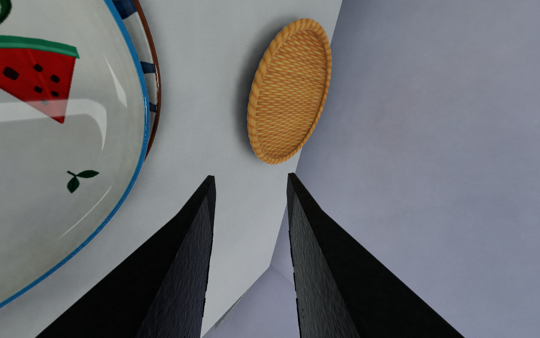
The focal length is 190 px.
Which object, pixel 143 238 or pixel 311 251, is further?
pixel 143 238

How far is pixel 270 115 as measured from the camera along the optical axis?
23.6 centimetres

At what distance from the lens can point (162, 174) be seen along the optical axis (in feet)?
0.535

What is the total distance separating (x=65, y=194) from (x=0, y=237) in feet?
0.099

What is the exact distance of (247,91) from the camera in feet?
0.656

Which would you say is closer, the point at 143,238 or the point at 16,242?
the point at 16,242

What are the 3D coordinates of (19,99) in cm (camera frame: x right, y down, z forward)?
(-11.4, -3.2, 7.2)

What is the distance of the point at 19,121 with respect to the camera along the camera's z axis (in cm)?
7.5

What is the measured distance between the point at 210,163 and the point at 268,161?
0.264ft

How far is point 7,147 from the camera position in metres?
0.075

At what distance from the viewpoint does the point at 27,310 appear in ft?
0.415

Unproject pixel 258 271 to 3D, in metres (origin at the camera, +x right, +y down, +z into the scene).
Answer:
(-0.039, 0.267, 0.513)

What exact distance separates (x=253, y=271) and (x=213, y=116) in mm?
426

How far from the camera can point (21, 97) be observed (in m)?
0.072

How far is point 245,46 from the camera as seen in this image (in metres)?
0.173

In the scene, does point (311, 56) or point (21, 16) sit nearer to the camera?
point (21, 16)

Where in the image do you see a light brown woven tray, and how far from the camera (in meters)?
(275,134), 0.265 meters

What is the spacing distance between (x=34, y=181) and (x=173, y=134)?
8.6cm
